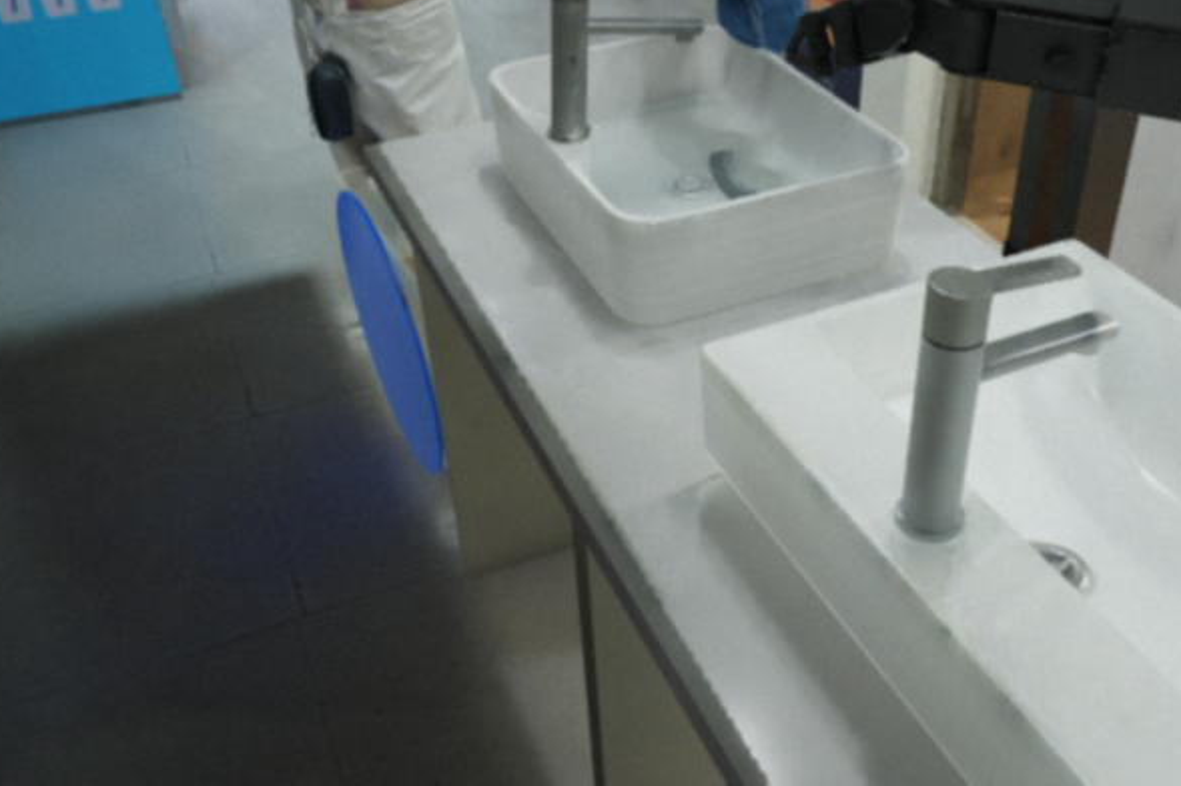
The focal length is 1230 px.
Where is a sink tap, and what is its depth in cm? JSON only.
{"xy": [953, 391], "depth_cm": 78.4}
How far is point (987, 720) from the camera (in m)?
0.779
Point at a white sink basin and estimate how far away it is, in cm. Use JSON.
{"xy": [634, 259], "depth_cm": 129.4}
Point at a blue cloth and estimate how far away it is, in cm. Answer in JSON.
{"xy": [760, 11], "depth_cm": 142.5}
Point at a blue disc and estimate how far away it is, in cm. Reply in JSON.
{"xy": [394, 361], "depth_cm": 225.3}
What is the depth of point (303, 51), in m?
2.433
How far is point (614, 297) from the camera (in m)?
1.347
